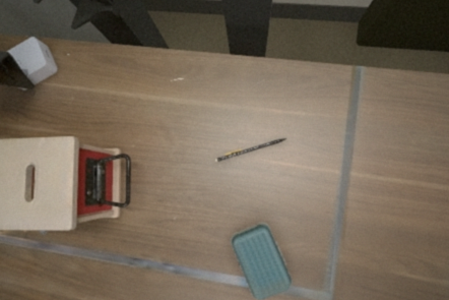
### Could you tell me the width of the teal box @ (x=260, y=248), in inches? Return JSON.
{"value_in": 3.0}

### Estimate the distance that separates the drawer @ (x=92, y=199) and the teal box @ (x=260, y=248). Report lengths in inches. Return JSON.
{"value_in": 12.5}

